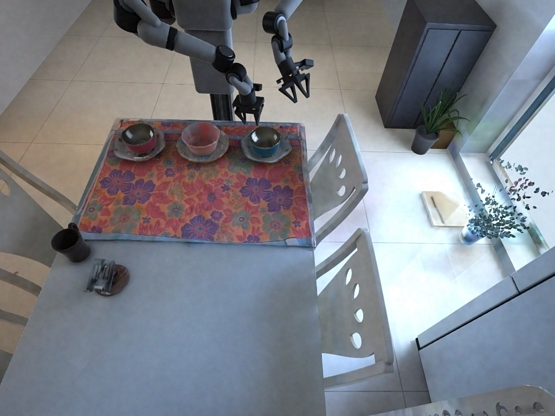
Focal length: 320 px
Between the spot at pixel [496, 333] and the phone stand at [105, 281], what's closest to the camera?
the phone stand at [105, 281]
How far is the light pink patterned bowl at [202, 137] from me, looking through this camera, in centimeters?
Depth: 128.6 cm.
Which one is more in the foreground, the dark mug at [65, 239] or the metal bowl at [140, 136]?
The dark mug is in front.
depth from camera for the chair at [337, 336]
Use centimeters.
The chair at [337, 336] sits about 93.2 cm away.
